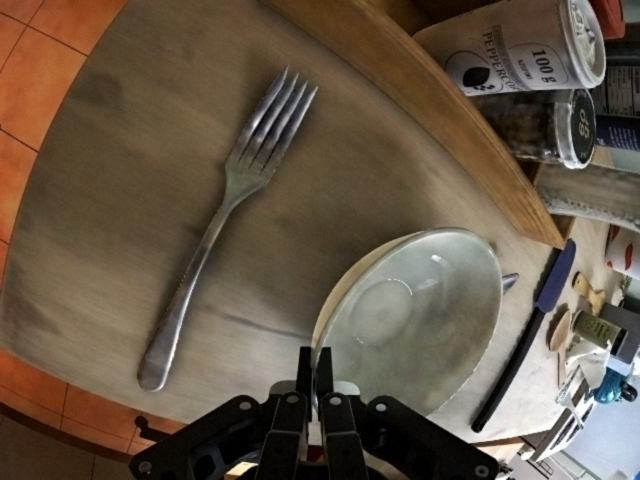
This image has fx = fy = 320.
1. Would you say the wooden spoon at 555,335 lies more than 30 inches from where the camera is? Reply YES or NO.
NO
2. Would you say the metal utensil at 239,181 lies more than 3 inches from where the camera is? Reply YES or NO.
YES
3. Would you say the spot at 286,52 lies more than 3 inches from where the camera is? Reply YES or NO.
YES
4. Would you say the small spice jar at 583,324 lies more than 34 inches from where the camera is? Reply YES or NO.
NO
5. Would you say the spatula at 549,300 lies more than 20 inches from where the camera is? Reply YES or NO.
NO
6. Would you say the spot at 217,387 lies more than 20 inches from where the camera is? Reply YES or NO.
NO
